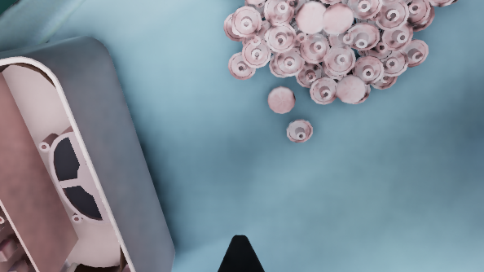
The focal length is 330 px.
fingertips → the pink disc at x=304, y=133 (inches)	3.6
